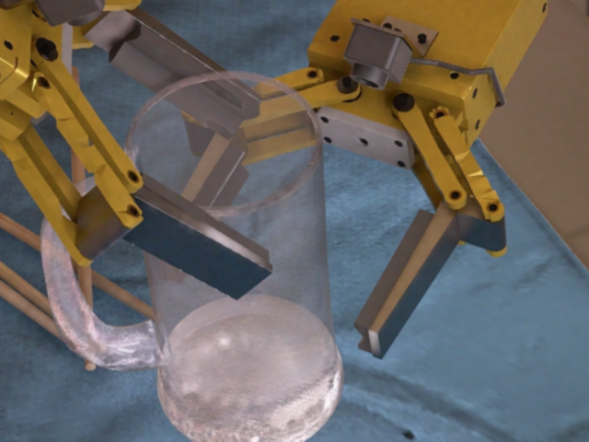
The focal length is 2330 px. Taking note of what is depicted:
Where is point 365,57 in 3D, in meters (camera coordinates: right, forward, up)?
(0.032, 1.053, 0.074)

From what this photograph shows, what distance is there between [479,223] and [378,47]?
3.64 inches

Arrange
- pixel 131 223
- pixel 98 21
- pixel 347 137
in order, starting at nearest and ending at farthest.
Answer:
pixel 131 223
pixel 98 21
pixel 347 137

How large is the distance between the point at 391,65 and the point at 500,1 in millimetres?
79

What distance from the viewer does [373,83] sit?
3.502ft

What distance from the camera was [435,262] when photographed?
1038 millimetres

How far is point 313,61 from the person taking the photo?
1100 mm

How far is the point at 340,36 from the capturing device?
1097 mm

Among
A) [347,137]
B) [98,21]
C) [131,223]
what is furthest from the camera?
[347,137]

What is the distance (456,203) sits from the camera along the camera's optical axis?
1036 mm

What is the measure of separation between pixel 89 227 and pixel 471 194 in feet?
0.830

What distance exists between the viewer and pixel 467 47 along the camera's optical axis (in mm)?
1084

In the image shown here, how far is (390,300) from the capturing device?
1015 mm

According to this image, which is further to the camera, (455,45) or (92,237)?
(455,45)

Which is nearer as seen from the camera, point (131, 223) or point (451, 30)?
point (131, 223)

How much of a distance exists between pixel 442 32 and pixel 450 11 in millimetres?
14

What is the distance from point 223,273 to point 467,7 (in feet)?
0.793

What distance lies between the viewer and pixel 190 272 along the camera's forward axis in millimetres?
918

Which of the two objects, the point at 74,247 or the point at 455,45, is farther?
the point at 455,45

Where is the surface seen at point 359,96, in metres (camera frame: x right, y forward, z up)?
(0.030, 1.092, 0.059)

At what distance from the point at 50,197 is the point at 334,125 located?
233 mm

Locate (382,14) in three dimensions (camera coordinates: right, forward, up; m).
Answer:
(0.042, 1.102, 0.098)

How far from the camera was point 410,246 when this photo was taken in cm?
103.2
